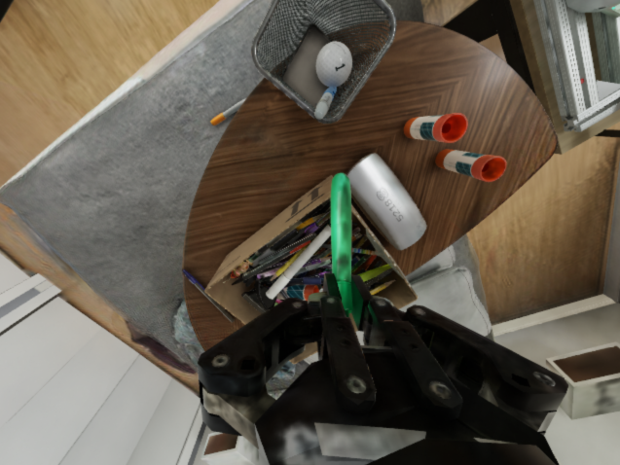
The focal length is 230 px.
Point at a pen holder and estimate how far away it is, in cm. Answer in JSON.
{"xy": [310, 84], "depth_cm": 30.4}
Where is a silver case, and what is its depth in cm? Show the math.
Position in the image: (384, 214)
Edges: (366, 216), (404, 188)
Size in pixels = √((404 − 366)² + (216 − 188)²) = 47 px
Actual size ≈ 6.8 cm
Depth = focal length × actual size ÷ size in pixels = 230 × 6.8 ÷ 47 = 33.3 cm
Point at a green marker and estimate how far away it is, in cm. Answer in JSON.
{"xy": [339, 243], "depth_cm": 17.2}
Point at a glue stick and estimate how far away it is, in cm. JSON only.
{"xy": [434, 129], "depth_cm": 24.8}
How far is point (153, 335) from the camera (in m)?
1.238
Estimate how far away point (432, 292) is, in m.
0.714
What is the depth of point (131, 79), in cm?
77.6
